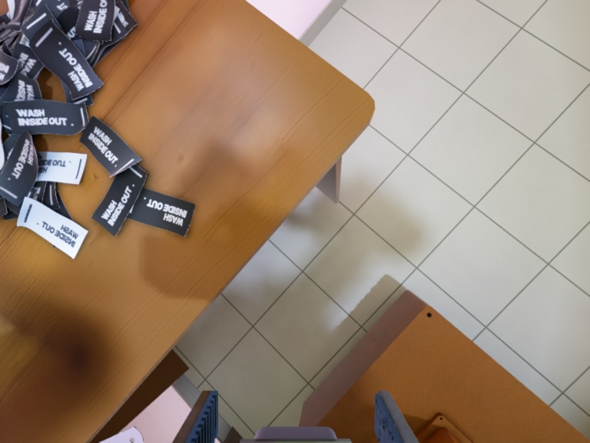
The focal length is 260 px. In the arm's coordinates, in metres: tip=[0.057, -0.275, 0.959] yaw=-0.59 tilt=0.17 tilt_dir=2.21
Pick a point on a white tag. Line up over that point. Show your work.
White tag: at (51, 230)
Where the gripper would land: (330, 261)
Error right in the image: about -0.326 m
Error up in the image: about 0.106 m
Image right, in the arm's axes = (cos(yaw), sin(yaw)) = (cos(-0.59), sin(-0.59)) = (0.831, -0.556)
Image up, in the arm's axes = (-sin(yaw), cos(yaw)) = (0.556, 0.831)
Move = error right * image right + error up * image up = -0.326 * (0.831, -0.556) + 0.106 * (0.556, 0.831) = (-0.212, 0.269) m
Goal = tip + move = (0.057, -0.275) + (-0.212, 0.269) = (-0.155, -0.006) m
Distance to move = sqrt((-0.212)^2 + 0.269^2) = 0.342 m
Lined up before moving (within 0.02 m)? 0.342 >= 0.02, so no
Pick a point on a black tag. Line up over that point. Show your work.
Black tag: at (160, 205)
Where the gripper would land: (330, 261)
Error right in the image: about -0.180 m
Error up in the image: about 0.134 m
Image right, in the arm's axes = (cos(yaw), sin(yaw)) = (cos(-0.59), sin(-0.59)) = (0.831, -0.556)
Image up, in the arm's axes = (-sin(yaw), cos(yaw)) = (0.556, 0.831)
Move = error right * image right + error up * image up = -0.180 * (0.831, -0.556) + 0.134 * (0.556, 0.831) = (-0.075, 0.211) m
Goal = tip + move = (0.057, -0.275) + (-0.075, 0.211) = (-0.018, -0.064) m
Distance to move = sqrt((-0.075)^2 + 0.211^2) = 0.224 m
Lined up before moving (within 0.02 m)? 0.224 >= 0.02, so no
